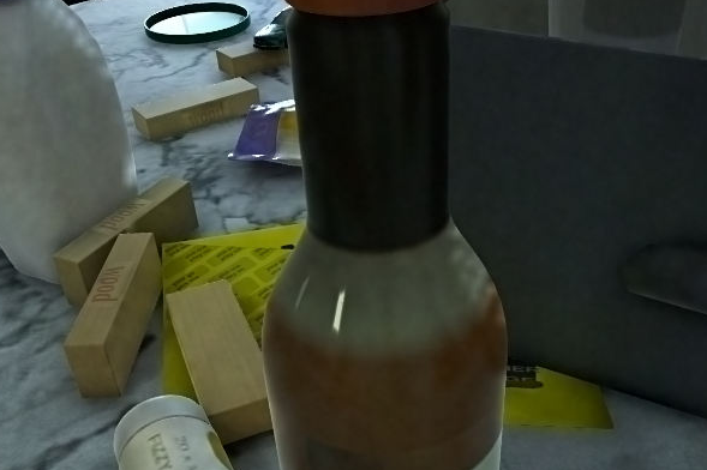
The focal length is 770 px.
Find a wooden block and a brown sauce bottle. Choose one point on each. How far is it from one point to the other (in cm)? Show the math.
Wooden block: pixel (233, 95), depth: about 47.4 cm
Brown sauce bottle: pixel (390, 464), depth: about 13.7 cm
Difference in the image plane: about 17.8 cm
Depth difference = 47.4 - 13.7 = 33.7 cm
Distance = sqrt(difference in the image plane^2 + depth difference^2) = sqrt(17.8^2 + 33.7^2) = 38.1 cm
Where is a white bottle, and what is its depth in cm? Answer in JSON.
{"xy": [1, 131], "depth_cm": 28.8}
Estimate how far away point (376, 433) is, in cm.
13.3
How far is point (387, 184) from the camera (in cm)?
11.8
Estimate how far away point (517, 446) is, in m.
0.25
